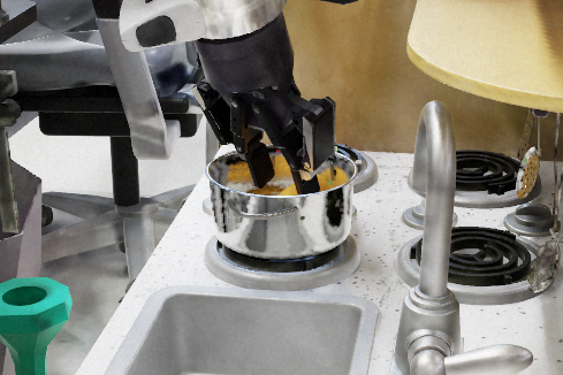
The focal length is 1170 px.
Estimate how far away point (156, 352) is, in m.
0.905
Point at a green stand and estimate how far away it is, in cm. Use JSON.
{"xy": [46, 301], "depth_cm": 170.4}
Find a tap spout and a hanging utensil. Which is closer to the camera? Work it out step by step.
Tap spout: at (441, 143), depth: about 76.8 cm
Hanging utensil: at (538, 154), depth: about 100.2 cm
Compare the depths: 76.8 < 100.2
Closer to the camera: tap spout
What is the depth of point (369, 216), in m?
1.109
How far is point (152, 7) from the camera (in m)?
0.887
